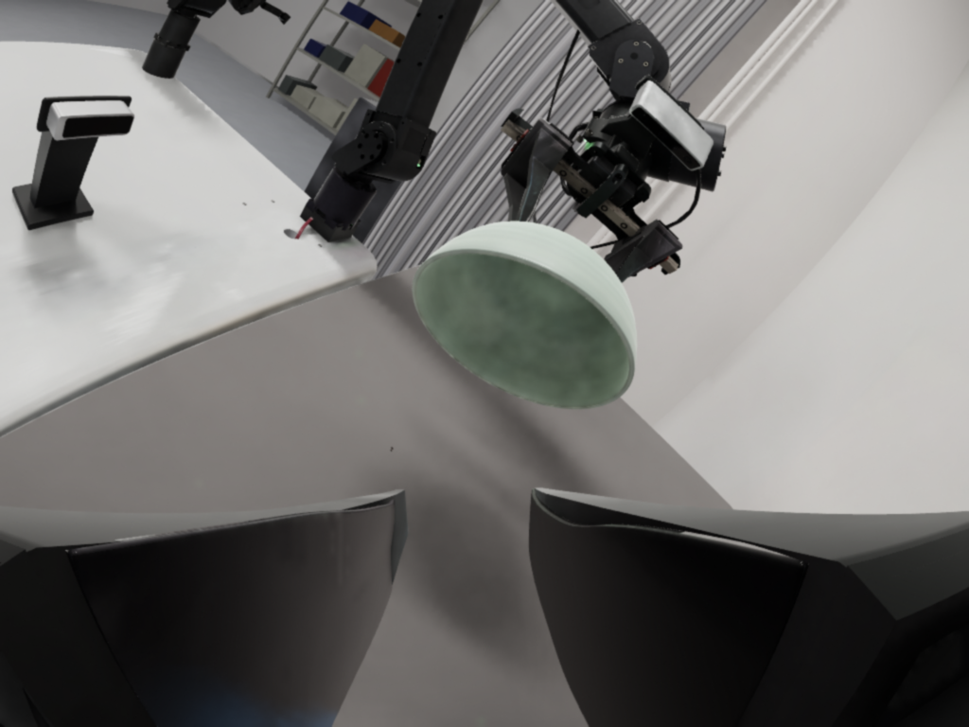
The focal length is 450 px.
Taken left-right from the claw, the spot at pixel (543, 626) is located 4.8 cm right.
To face the green bowl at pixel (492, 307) head-on, the hand should translate 0.9 cm right and 3.5 cm up.
With the gripper as reference, the spot at pixel (144, 460) sits to the left.
For the jaws to point directly at the spot at pixel (543, 626), the camera frame direction is down.
